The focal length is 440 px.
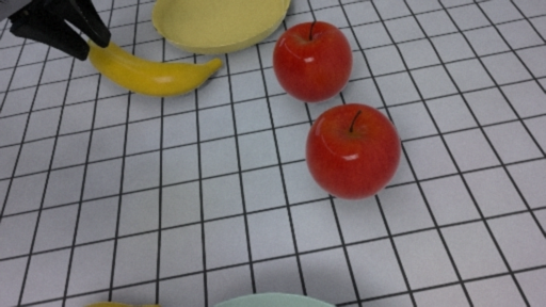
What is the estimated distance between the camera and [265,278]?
36.1 centimetres

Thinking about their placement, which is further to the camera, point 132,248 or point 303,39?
point 303,39

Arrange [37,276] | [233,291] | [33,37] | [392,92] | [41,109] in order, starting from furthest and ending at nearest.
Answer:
[41,109], [392,92], [33,37], [37,276], [233,291]

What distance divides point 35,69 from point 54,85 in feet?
0.168

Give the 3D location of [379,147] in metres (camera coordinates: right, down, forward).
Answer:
(0.082, -0.005, 0.343)

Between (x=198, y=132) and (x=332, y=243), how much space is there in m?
0.189

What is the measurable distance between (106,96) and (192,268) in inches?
10.14

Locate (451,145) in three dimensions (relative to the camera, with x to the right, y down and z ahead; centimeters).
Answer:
(17.0, -0.8, 42.3)

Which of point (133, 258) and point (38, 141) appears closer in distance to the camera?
point (133, 258)

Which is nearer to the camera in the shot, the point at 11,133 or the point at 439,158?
the point at 439,158

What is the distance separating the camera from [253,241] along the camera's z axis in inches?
15.11

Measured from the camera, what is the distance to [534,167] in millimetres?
397

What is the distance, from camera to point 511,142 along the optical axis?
1.368ft

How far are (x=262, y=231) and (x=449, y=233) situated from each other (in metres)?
0.156

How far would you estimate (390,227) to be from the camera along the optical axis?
37.7cm

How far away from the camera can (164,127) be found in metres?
0.482

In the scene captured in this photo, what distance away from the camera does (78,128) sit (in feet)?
1.632

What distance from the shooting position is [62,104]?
1.721 feet

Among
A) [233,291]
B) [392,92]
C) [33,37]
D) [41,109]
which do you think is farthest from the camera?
[41,109]

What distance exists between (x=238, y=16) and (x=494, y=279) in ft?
1.416

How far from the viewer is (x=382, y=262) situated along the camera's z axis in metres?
0.358

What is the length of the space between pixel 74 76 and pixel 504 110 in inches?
19.58

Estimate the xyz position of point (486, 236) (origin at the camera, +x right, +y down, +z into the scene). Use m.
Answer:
(0.175, 0.068, 0.362)
